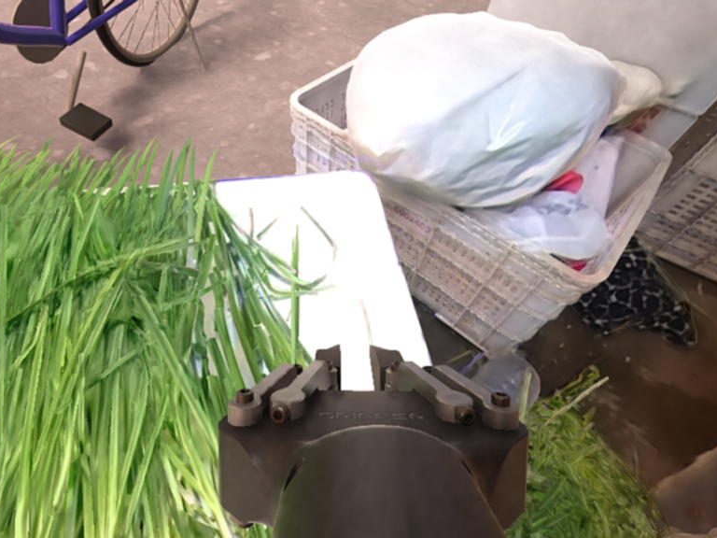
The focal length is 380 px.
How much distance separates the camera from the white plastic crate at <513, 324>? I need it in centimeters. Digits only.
68.0
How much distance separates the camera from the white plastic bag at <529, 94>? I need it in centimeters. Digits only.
42.3
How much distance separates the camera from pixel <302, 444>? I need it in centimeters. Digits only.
9.8
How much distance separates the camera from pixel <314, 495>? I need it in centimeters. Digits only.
6.9
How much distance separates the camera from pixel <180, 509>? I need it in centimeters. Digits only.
24.6
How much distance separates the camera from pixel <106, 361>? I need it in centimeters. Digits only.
26.3
